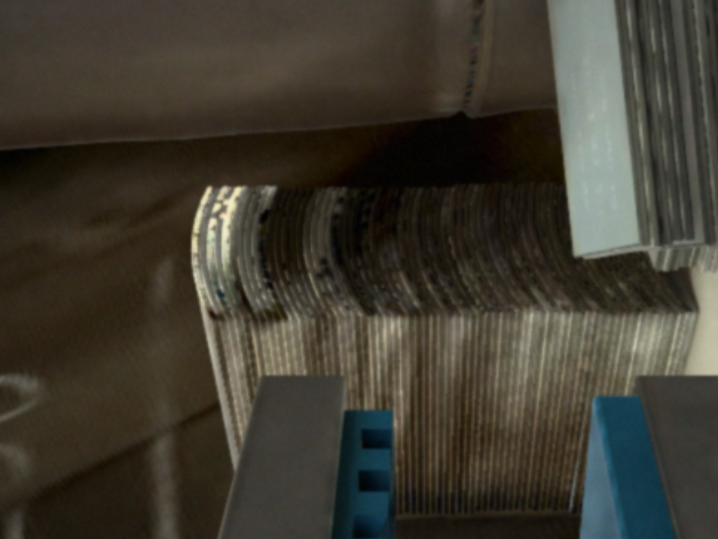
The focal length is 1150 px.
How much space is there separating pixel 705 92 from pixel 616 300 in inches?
5.40

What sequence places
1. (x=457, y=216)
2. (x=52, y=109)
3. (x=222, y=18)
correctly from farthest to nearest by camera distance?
1. (x=457, y=216)
2. (x=52, y=109)
3. (x=222, y=18)

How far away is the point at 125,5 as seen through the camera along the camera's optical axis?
34.0cm

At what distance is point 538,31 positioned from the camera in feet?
1.164

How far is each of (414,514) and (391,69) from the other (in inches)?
7.14

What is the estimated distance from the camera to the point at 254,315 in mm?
372

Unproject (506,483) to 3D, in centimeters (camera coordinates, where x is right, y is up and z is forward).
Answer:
(5.6, -8.2, 43.4)

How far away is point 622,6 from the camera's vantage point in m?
0.249

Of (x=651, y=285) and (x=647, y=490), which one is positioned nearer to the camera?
(x=647, y=490)

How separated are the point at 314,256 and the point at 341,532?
324 millimetres

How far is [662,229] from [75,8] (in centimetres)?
18.7

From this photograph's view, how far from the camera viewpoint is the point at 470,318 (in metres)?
0.370

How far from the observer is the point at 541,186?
41.2 cm

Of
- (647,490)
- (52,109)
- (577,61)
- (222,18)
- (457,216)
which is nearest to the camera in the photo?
(647,490)

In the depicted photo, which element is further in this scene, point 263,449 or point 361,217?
point 361,217

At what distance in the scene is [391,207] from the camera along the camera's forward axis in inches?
16.09

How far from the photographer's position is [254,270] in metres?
0.387

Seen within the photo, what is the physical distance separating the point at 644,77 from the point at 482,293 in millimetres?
136

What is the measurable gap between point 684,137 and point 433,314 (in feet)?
0.447

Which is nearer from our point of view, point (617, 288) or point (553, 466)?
point (617, 288)

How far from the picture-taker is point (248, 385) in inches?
15.53

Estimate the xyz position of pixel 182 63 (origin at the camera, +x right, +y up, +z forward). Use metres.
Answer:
(-0.054, 0.063, 0.355)

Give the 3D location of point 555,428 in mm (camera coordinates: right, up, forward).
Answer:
(71, -57, 409)
